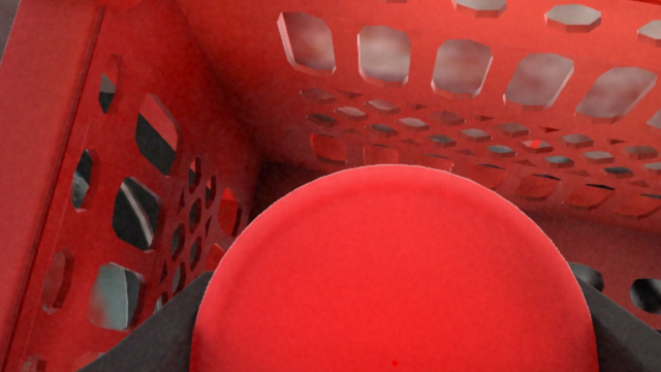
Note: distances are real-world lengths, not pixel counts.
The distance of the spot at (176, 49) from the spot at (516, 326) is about 9.2 centimeters.
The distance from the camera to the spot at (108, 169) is 13.7 centimeters.
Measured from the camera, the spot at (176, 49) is 15.9 centimeters away.
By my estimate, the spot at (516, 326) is 10.1 centimeters from the camera.
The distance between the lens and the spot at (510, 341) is 10.1 centimeters.
